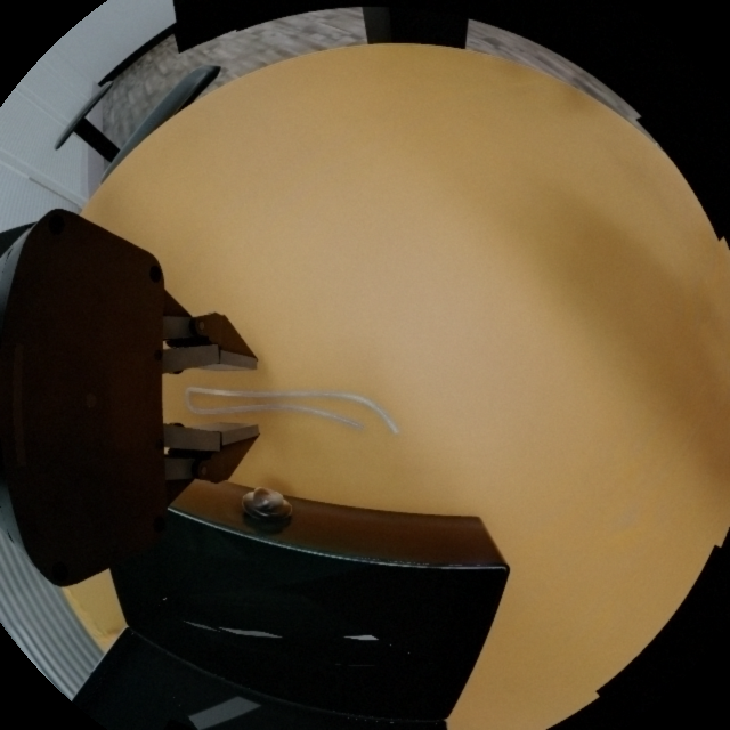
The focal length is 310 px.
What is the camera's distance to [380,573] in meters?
0.16

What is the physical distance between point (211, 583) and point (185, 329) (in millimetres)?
204

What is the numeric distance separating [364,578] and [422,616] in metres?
0.05

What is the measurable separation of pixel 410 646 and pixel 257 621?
0.385ft

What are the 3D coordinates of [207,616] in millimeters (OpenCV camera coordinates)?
(-134, 213, 175)

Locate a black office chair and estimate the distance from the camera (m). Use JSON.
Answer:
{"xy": [156, 119], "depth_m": 0.252}

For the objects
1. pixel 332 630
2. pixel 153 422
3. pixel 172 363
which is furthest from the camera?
pixel 332 630

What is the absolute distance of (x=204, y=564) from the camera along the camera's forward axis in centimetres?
17.9

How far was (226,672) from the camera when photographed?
12.0 centimetres

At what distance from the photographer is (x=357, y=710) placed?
10.6 cm

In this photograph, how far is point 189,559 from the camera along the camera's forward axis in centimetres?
18.1

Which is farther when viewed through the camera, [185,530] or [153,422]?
[185,530]

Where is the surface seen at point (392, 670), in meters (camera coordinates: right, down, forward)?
(0.021, 0.225, 0.147)

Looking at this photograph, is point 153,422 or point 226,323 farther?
point 226,323

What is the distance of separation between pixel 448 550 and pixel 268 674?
16.8cm

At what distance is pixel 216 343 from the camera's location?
12.3 centimetres

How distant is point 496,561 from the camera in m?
0.11

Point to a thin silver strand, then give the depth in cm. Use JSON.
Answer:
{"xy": [295, 408], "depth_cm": 18.0}

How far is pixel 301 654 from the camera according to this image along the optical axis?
0.515ft
